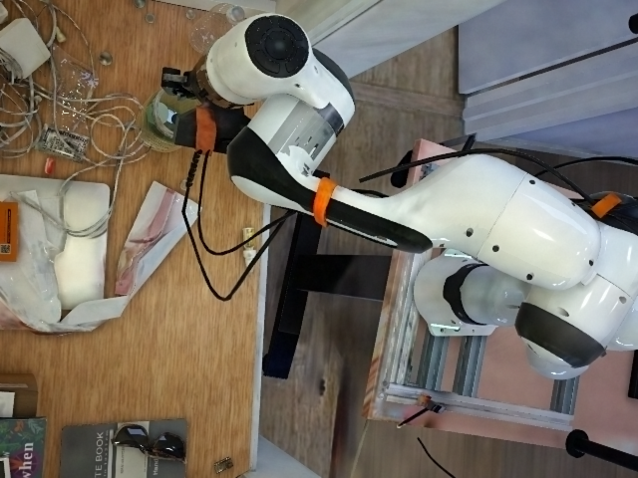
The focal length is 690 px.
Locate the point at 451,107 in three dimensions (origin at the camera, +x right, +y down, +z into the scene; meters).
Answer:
(0.456, -0.456, 2.395)

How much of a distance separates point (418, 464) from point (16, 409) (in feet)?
5.314

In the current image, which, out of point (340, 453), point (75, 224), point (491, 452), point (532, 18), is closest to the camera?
point (75, 224)

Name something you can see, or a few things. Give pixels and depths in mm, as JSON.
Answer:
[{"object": "tangled white cables", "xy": [2, 132], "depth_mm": 1128}, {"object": "white pink cloth", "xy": [33, 307], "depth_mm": 1134}, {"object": "small clear bag", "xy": [69, 77], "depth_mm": 1176}, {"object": "white square adapter", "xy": [35, 50], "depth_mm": 1130}]

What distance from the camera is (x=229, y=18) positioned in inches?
43.94

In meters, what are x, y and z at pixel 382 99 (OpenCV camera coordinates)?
(0.208, -0.461, 2.284)

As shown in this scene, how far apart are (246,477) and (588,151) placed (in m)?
1.854

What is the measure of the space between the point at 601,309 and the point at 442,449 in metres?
1.715

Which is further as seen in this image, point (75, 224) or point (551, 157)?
point (551, 157)

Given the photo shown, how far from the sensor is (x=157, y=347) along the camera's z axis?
124.1 centimetres

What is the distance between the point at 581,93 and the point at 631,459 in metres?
0.989

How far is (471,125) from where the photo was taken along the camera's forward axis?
2.395 m

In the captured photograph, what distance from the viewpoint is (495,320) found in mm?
1240

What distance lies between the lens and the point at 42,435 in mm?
961

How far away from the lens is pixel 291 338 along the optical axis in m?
1.991

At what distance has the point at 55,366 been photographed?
117.0cm

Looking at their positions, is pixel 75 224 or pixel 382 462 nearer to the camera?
pixel 75 224

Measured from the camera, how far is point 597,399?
168.1 centimetres
